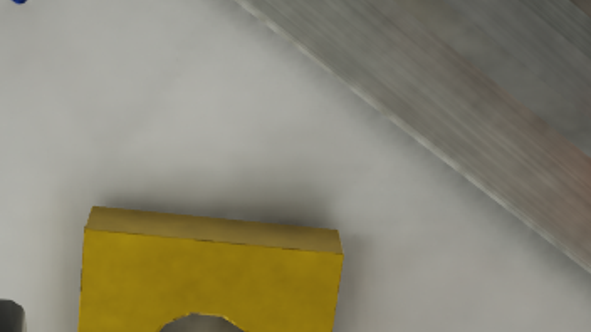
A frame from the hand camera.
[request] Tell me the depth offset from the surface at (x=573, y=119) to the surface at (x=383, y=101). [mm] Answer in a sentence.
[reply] The camera's distance to the surface at (x=383, y=101) is greater than its distance to the surface at (x=573, y=119) by 45 millimetres.
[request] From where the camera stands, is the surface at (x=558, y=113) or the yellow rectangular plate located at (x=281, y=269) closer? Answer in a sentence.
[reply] Looking at the surface at (x=558, y=113) and the yellow rectangular plate located at (x=281, y=269), the camera sits closer to the surface at (x=558, y=113).
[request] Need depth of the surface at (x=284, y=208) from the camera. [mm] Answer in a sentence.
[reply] Relative to the camera, the surface at (x=284, y=208) sits at a depth of 249 millimetres.
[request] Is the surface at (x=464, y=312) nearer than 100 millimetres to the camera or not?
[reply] no
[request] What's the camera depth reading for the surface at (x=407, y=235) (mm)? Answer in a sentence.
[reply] The z-distance from the camera to the surface at (x=407, y=235) is 252 millimetres.
